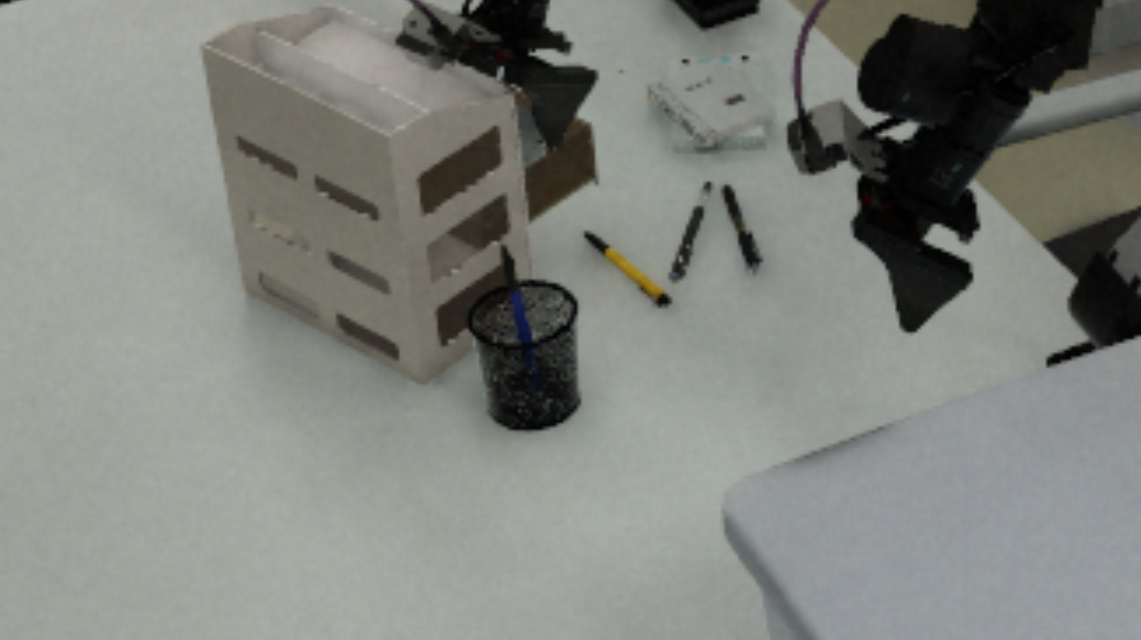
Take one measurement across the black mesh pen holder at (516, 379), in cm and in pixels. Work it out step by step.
True size ≈ 8.4 cm
Edge pixels: (476, 357), (577, 352)
Size in the image = √((577 − 476)² + (357 − 352)²) = 101 px
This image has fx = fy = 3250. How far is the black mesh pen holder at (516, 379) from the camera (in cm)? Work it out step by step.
Distance = focal length × true size / size in the image = 3250 × 8.4 / 101 = 270.3 cm
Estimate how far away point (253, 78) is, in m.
2.740
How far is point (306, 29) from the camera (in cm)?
286.3
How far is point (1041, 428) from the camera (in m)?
2.342
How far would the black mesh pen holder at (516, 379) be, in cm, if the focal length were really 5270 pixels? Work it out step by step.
Distance = focal length × true size / size in the image = 5270 × 8.4 / 101 = 438.3 cm
